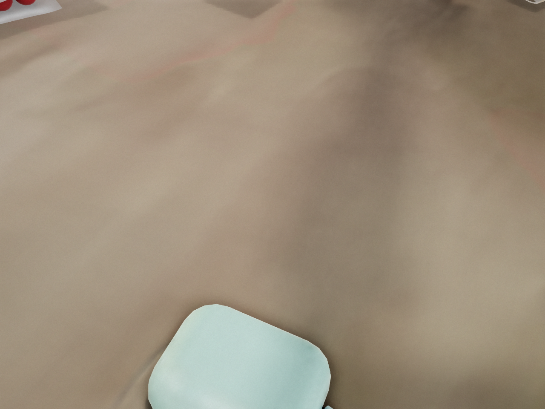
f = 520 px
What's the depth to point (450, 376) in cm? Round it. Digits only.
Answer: 18
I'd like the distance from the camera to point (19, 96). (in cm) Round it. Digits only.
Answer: 28
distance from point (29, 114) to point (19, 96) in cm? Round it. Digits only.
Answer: 2
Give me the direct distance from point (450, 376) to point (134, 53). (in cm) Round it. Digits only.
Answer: 25
